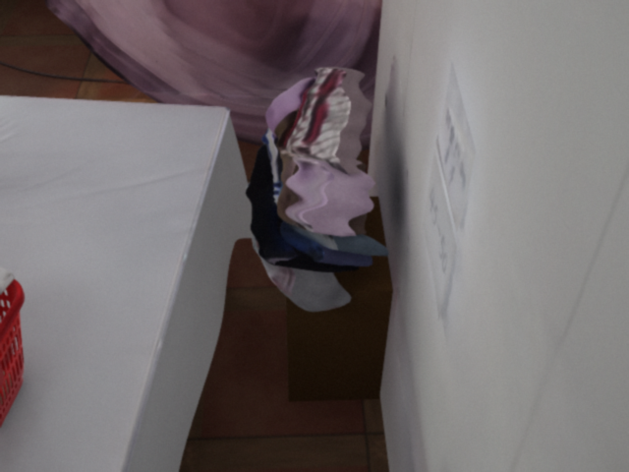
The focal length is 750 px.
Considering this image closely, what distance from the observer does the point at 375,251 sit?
176.6 cm

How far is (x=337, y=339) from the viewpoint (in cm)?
213.8

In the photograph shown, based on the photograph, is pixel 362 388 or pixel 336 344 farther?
pixel 362 388

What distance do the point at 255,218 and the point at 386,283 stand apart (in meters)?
0.44

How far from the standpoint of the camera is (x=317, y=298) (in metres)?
1.93

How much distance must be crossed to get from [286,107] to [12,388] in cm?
88.0

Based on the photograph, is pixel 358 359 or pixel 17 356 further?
pixel 358 359

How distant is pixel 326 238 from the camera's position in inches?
68.14

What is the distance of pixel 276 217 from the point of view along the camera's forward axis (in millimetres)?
1771

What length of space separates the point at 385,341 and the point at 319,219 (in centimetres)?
60.1

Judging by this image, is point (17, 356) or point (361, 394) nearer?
point (17, 356)

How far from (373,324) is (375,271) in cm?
15.5

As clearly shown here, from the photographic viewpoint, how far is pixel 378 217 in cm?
220.1

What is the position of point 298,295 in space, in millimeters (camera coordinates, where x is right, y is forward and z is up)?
(-41, 1902, -150)

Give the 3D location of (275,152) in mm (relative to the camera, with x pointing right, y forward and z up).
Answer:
(-96, 1854, 205)

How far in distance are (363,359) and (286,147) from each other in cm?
75.3

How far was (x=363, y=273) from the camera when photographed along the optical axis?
2.04 meters

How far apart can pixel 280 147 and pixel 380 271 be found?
482 mm

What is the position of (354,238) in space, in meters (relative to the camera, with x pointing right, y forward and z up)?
(0.092, 1.745, -0.006)

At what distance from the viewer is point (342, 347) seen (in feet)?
7.10

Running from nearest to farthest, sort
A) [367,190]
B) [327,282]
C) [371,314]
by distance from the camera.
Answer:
[367,190], [327,282], [371,314]

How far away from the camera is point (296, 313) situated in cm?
204.9

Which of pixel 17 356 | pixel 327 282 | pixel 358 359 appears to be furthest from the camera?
pixel 358 359
